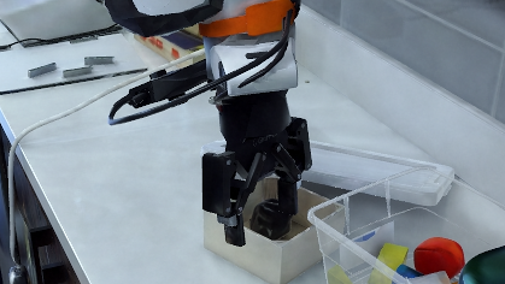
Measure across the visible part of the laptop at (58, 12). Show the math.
True size ≈ 23.6 cm
Opposite edges: (2, 23), (102, 5)
Size in pixels = √((102 - 2)² + (23 - 5)²) = 102 px
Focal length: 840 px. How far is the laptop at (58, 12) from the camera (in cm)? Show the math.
Distance = focal length × true size / size in pixels = 840 × 23.6 / 102 = 194.4 cm
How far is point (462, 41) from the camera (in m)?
1.21
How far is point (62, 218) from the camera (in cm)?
120.8
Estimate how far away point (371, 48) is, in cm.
141.5
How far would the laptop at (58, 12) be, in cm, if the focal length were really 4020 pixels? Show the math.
Distance = focal length × true size / size in pixels = 4020 × 23.6 / 102 = 930.1 cm
